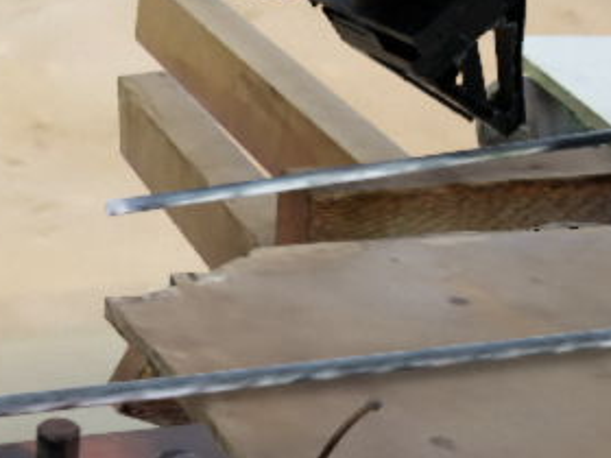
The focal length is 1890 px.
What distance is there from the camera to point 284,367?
25.54 inches

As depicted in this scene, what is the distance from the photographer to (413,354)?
2.193 feet

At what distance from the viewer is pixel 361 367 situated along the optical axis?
659 mm

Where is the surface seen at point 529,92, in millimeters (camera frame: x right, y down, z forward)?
(123, -75, 1055)

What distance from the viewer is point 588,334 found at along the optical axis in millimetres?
698

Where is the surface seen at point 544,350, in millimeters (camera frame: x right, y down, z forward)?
(86, 44, 690)

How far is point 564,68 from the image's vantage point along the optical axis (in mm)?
1062

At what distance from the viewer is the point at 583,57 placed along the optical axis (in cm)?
108.5

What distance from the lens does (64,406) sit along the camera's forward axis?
61.6 cm

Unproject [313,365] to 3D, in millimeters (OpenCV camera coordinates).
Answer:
(3, 47, 653)

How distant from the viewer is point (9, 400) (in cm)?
60.8

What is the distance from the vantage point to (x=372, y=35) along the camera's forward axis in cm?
85.5
